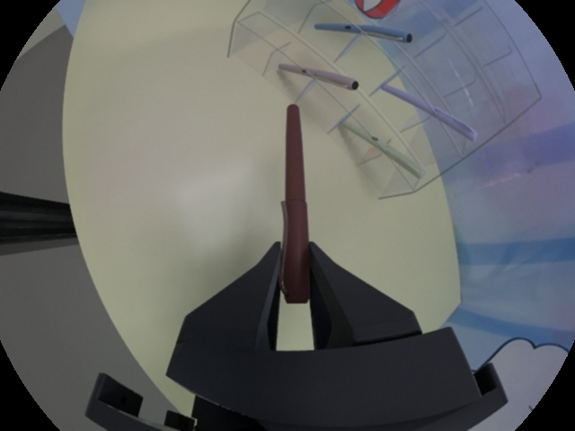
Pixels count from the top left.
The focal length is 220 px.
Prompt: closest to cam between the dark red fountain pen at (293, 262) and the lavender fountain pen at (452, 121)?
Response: The dark red fountain pen is closest.

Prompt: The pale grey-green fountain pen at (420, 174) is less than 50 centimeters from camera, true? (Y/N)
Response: Y

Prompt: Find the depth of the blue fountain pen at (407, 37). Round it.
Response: About 13 centimeters.

